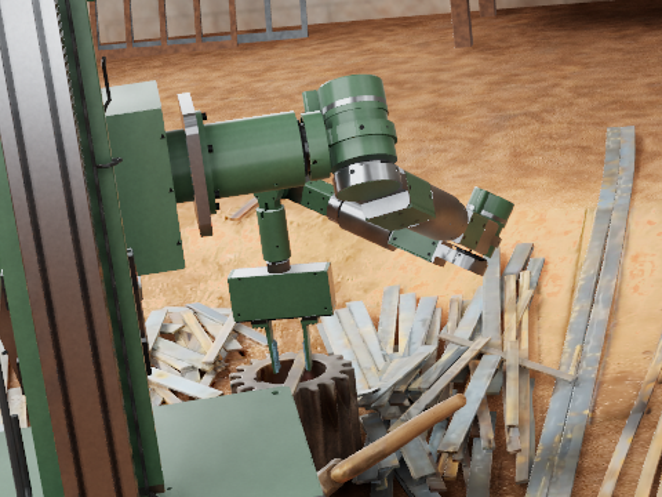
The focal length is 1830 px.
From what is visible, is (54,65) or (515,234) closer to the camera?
(54,65)

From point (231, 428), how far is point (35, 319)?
1.647 ft

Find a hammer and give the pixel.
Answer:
(359, 460)

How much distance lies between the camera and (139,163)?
2.16 m

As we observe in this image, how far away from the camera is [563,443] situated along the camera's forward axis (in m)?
2.77

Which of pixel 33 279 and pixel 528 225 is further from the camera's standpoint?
pixel 528 225

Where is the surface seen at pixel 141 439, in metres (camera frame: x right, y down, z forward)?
(-0.220, 0.222, 2.126)

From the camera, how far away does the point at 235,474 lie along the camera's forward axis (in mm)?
2281

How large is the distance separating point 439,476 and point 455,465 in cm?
3.9

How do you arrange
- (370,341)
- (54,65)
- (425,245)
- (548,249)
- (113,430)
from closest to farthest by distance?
(54,65)
(113,430)
(425,245)
(370,341)
(548,249)

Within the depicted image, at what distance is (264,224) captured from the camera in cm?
273.0

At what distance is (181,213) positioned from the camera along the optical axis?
410.3 centimetres

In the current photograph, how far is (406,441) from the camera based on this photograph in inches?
104.22

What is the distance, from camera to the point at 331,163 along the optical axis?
2253mm

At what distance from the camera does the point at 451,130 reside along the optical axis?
173.74 inches

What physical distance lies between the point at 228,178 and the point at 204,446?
0.38 m

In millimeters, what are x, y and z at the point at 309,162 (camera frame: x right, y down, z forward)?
(-26, -106, 2246)

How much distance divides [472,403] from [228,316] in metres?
0.77
